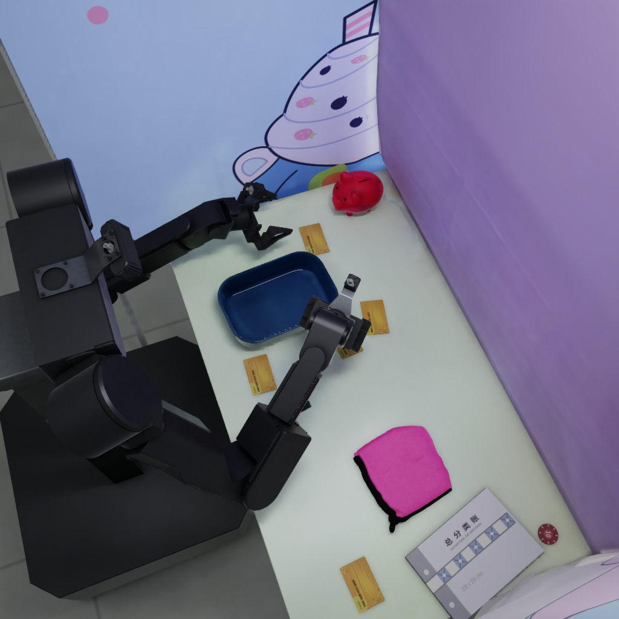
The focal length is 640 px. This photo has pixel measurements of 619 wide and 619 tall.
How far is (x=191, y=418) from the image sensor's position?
3.476 ft

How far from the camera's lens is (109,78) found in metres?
1.100

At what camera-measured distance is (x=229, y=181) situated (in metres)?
1.473

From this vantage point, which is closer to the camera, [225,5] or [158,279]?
[225,5]

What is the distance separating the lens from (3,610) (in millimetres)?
1826

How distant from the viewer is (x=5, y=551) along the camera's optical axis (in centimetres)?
189.5

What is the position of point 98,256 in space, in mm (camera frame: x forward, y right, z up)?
(947, -313, 80)

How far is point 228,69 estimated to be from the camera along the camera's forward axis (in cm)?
118.6

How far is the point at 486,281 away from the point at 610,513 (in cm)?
45.9

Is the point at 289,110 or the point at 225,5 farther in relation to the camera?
the point at 289,110

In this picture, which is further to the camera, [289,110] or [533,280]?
[289,110]

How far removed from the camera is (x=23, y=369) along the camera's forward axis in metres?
1.018

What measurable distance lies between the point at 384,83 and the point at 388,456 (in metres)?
0.774

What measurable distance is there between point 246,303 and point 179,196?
287mm

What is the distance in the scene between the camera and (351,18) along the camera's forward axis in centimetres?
119.0

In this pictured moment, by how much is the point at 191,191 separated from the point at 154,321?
899 millimetres

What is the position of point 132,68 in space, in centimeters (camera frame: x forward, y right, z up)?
(110.1, -30.7, 41.8)
